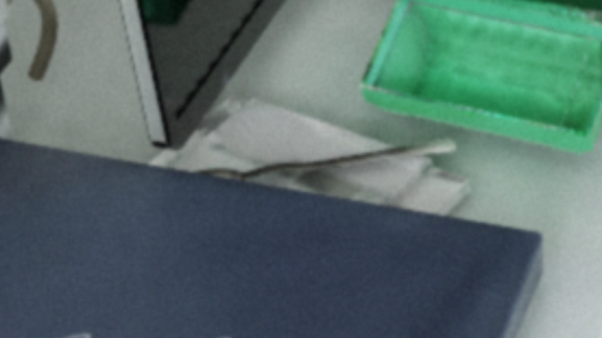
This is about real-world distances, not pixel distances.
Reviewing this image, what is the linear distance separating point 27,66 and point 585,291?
0.401m

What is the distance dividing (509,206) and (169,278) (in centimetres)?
20.5

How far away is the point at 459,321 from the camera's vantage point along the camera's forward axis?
106.9cm

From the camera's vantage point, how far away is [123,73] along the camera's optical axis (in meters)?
1.331

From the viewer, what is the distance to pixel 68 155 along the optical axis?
1188 millimetres

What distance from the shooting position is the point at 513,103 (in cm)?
124.7

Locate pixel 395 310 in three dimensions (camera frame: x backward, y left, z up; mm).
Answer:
(-1078, -47, -71)

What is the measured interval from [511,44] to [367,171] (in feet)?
0.404

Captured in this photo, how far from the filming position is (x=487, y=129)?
4.012 feet

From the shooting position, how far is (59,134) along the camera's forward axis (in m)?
1.289

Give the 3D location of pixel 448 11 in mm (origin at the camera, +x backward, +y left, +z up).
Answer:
(-1264, -86, 92)

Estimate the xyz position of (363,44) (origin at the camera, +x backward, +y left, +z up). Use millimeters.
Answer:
(-1329, -38, 76)

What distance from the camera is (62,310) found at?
1.098 m

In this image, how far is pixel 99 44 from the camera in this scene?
1357mm

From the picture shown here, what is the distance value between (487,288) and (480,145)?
17.3 cm

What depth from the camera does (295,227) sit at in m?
1.130

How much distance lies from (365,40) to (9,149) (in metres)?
0.249

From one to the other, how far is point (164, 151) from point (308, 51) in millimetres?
130
